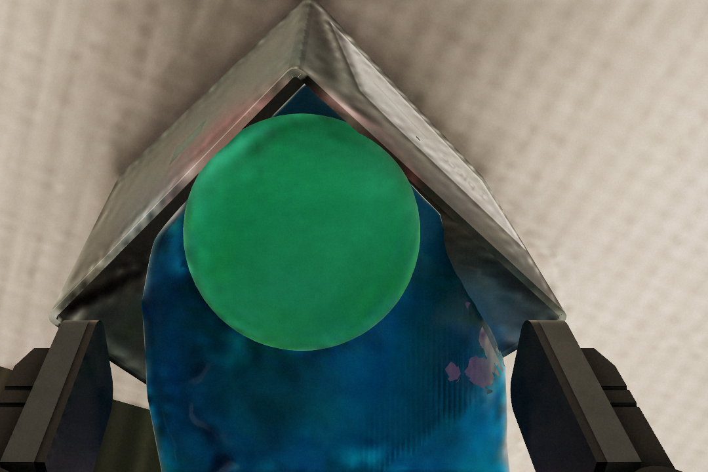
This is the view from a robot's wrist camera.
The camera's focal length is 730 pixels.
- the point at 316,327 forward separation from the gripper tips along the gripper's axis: 0.021 m.
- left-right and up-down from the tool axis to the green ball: 0.004 m to the left, 0.002 m up.
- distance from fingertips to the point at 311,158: 0.044 m.
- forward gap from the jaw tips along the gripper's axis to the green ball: 0.020 m.
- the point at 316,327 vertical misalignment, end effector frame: 0.013 m down.
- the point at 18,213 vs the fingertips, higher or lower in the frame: Higher.
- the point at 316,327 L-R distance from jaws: 0.002 m to the right.
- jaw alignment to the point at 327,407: 0.007 m to the right, 0.062 m down.
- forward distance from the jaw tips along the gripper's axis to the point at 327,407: 0.047 m.
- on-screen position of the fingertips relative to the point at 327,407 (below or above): Above.
